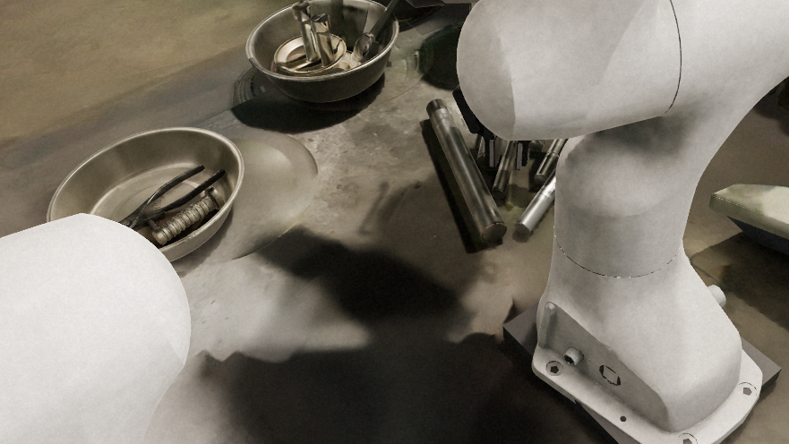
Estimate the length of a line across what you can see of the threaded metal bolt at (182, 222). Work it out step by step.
True size: about 9.2 cm
Opposite edges: (158, 242), (220, 193)
Size in pixels = sqrt((220 - 158)^2 + (242 - 193)^2) = 79 px
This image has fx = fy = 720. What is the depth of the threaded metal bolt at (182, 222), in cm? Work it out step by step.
Depth = focal length * true size / size in pixels = 720 * 9.2 / 79 = 83.8 cm
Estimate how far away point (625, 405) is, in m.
0.651
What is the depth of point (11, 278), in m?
0.306
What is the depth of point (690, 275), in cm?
63.4
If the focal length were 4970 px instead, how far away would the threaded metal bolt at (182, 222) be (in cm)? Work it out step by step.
Depth = focal length * true size / size in pixels = 4970 * 9.2 / 79 = 578.8 cm
